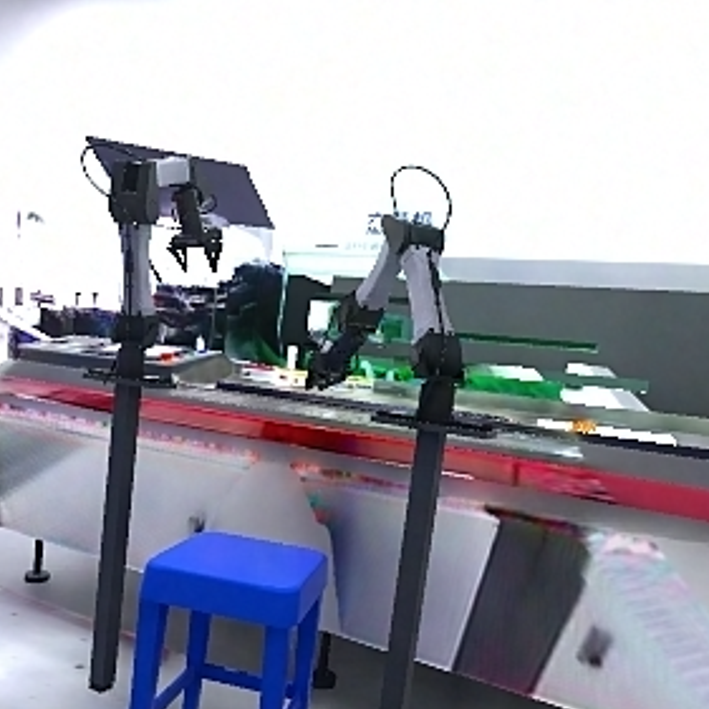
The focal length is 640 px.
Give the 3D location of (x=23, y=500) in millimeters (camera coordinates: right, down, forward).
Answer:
(-1014, 455, 1865)

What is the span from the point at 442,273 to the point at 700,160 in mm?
521

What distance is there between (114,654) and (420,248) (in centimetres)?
115.2

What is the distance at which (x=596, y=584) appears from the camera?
4.023 feet

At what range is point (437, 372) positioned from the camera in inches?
44.48

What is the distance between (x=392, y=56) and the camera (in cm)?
160.5

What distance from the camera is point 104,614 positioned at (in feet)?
4.58

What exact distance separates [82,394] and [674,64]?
160.9cm

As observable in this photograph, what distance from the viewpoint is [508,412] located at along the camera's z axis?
5.425ft

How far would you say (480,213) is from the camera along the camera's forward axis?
4.776 feet

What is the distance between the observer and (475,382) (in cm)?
186.1

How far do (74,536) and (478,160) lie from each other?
1460 mm

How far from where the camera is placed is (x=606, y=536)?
123.5cm

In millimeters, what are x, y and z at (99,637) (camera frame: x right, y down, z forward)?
(-599, 666, 1398)
